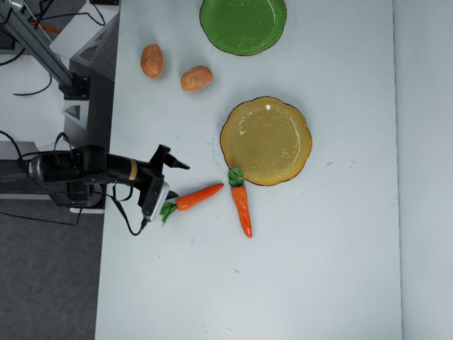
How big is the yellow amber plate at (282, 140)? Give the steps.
Actual size: about 24.3 cm
Edges: (225, 122), (306, 160)
Apparent size = sqrt((306 - 225)^2 + (160 - 122)^2) = 89 px
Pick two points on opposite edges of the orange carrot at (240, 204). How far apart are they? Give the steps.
Actual size: about 16.5 cm
Edges: (235, 174), (246, 235)
Apparent size = sqrt((246 - 235)^2 + (235 - 174)^2) = 62 px
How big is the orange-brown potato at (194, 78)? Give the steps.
Actual size: about 9.4 cm
Edges: (182, 88), (209, 68)
Apparent size = sqrt((209 - 182)^2 + (88 - 68)^2) = 34 px
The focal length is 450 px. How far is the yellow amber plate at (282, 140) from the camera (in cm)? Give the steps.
Distance from the camera = focal length * actual size / apparent size = 450 * 24.3 / 89 = 122.9 cm
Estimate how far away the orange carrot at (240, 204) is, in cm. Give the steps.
Distance from the camera = focal length * actual size / apparent size = 450 * 16.5 / 62 = 119.8 cm
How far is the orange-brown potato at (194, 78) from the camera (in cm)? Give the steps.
Distance from the camera = focal length * actual size / apparent size = 450 * 9.4 / 34 = 124.4 cm
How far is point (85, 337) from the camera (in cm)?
188.0
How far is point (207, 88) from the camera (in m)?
1.29
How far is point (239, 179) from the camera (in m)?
1.22
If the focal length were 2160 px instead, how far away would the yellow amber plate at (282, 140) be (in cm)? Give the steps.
Distance from the camera = focal length * actual size / apparent size = 2160 * 24.3 / 89 = 589.8 cm
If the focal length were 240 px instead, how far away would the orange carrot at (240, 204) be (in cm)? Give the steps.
Distance from the camera = focal length * actual size / apparent size = 240 * 16.5 / 62 = 63.9 cm
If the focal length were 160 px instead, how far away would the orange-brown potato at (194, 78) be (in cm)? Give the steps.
Distance from the camera = focal length * actual size / apparent size = 160 * 9.4 / 34 = 44.2 cm
